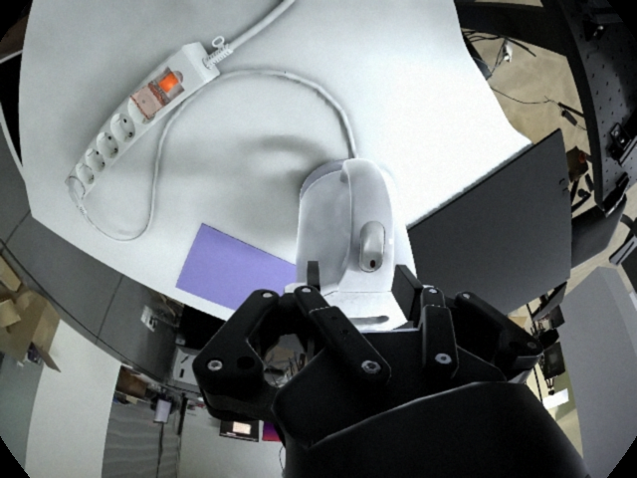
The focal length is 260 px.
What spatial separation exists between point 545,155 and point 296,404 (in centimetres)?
43.3

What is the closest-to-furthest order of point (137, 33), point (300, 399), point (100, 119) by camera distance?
1. point (300, 399)
2. point (137, 33)
3. point (100, 119)

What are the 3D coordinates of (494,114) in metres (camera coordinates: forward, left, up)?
(0.245, -0.221, 0.157)

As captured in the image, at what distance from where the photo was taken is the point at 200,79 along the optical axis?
196 mm

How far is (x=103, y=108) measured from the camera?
0.761ft

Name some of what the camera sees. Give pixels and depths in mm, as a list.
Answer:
- kettle cord (203,88): 231 mm
- power cable (234,44): 189 mm
- white power strip (144,97): 191 mm

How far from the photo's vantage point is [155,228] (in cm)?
40.6

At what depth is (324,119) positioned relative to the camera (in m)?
0.27

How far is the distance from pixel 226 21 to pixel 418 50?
0.20 m

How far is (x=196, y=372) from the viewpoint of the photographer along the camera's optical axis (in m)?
0.07

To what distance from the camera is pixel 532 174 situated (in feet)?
0.96

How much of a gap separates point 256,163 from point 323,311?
0.868 ft

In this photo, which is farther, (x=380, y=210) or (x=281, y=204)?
(x=281, y=204)

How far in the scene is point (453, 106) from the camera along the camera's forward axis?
0.811 feet

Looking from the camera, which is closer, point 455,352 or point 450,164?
point 455,352

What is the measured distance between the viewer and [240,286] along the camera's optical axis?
1.742ft

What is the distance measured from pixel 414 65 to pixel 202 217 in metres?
0.37

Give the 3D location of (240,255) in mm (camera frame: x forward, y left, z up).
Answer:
(452, 141, -30)
